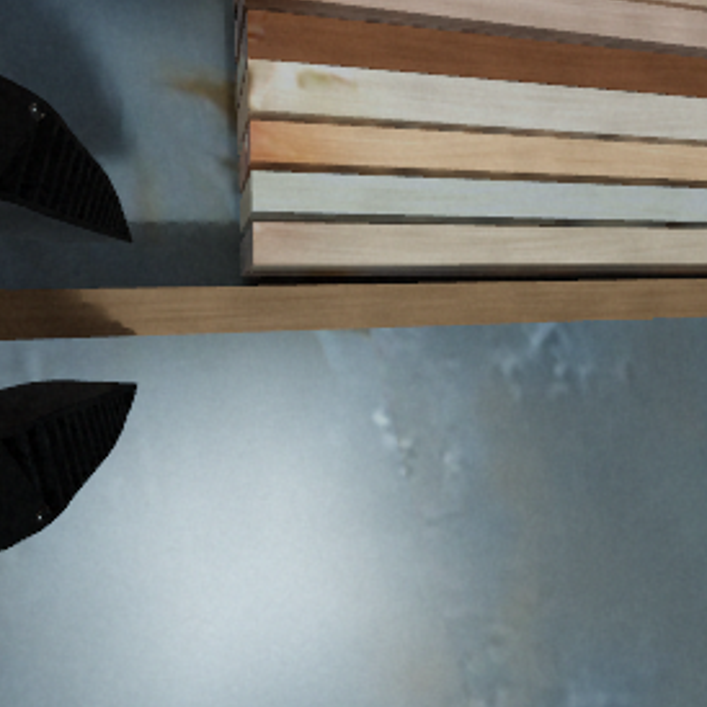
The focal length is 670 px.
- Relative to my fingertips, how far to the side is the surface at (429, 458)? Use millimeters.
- Right: 85 millimeters.
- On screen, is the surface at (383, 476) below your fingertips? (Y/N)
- Y.
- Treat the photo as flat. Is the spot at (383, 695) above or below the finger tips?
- Below.
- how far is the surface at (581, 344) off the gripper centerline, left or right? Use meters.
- Right: 0.154 meters.
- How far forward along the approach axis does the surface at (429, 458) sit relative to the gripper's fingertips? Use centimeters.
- 12.3 centimeters.
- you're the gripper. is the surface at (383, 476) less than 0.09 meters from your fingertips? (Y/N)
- N.
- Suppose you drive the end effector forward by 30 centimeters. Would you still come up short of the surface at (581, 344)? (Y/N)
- N.
